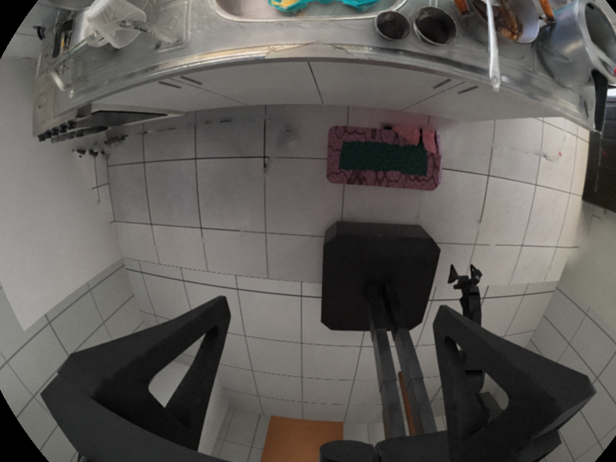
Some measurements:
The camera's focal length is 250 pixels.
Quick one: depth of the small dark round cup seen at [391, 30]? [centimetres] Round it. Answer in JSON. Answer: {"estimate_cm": 33}
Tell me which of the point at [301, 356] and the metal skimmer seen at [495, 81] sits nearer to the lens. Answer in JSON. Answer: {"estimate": "metal skimmer seen at [495, 81]"}
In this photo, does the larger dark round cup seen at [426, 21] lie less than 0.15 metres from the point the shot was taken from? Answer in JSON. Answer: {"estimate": false}
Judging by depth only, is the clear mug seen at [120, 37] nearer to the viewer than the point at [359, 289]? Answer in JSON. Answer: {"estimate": true}
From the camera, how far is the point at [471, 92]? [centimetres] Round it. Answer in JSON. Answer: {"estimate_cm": 51}
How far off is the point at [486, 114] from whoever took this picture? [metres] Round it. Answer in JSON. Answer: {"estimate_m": 0.73}
